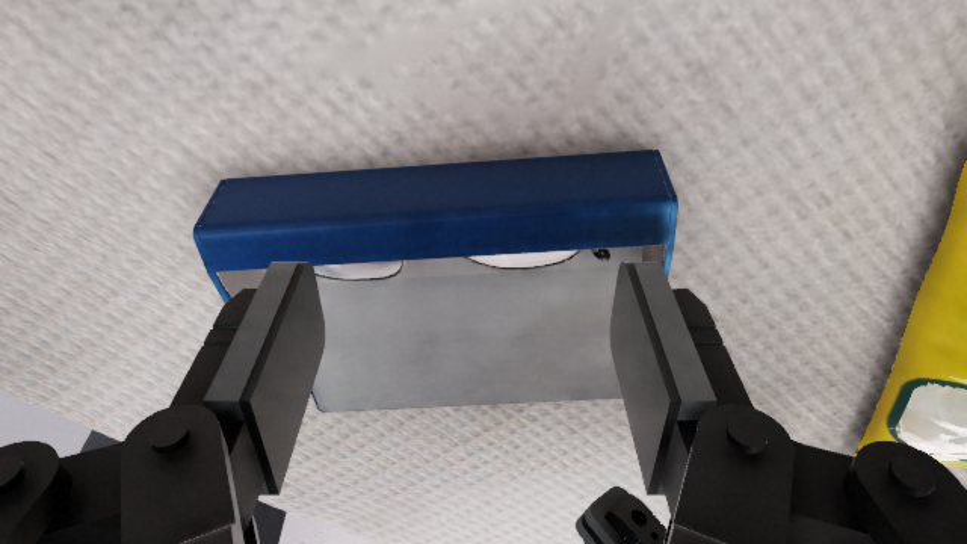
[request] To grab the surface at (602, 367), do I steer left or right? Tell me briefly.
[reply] Right, as far as I can tell.
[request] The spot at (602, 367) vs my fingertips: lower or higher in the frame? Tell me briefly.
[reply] In the frame, the spot at (602, 367) appears lower than the fingertips.
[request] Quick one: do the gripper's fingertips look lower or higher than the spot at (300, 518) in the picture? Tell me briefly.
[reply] In the picture, the gripper's fingertips appear higher than the spot at (300, 518).
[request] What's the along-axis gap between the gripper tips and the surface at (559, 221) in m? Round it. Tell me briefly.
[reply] Estimated 0.08 m.
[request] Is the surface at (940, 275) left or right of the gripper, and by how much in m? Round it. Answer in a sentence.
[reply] It's 0.18 m right.
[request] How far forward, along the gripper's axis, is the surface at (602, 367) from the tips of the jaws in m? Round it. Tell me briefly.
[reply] Approx. 0.12 m.
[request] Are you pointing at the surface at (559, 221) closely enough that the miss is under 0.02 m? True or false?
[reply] False.
